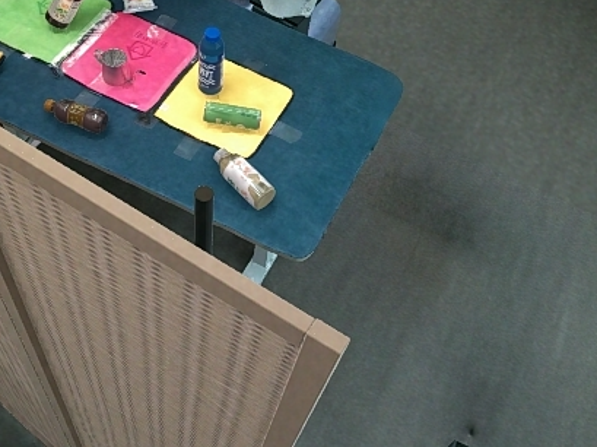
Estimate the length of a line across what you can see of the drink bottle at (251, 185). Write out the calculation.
Real size: about 16.6 cm
Endpoints: (222, 156), (268, 202)
Size in pixels = sqrt((268 - 222)^2 + (202 - 156)^2) = 65 px
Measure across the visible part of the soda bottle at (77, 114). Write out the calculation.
Real size: about 14.0 cm
Endpoints: (51, 106), (106, 124)
Size in pixels = sqrt((106 - 51)^2 + (124 - 106)^2) = 58 px
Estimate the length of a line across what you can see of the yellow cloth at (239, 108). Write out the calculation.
Real size: about 35.3 cm
Endpoints: (156, 110), (287, 107)
Size in pixels = sqrt((287 - 156)^2 + (110 - 107)^2) = 131 px
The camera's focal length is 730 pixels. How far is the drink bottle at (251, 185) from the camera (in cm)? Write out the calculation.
Distance from the camera = focal length * real size / size in pixels = 730 * 16.6 / 65 = 186.4 cm
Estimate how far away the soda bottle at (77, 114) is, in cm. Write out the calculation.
Distance from the camera = focal length * real size / size in pixels = 730 * 14.0 / 58 = 176.2 cm
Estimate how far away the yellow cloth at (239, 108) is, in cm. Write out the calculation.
Distance from the camera = focal length * real size / size in pixels = 730 * 35.3 / 131 = 196.7 cm
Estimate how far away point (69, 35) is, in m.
2.049
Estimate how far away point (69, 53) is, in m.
2.012
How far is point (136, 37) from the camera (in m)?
2.086
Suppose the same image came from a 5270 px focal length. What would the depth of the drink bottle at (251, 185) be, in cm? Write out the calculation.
Distance from the camera = focal length * real size / size in pixels = 5270 * 16.6 / 65 = 1345.9 cm
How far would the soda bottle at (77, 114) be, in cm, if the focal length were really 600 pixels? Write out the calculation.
Distance from the camera = focal length * real size / size in pixels = 600 * 14.0 / 58 = 144.8 cm
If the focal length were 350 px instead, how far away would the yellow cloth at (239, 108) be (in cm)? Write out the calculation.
Distance from the camera = focal length * real size / size in pixels = 350 * 35.3 / 131 = 94.3 cm
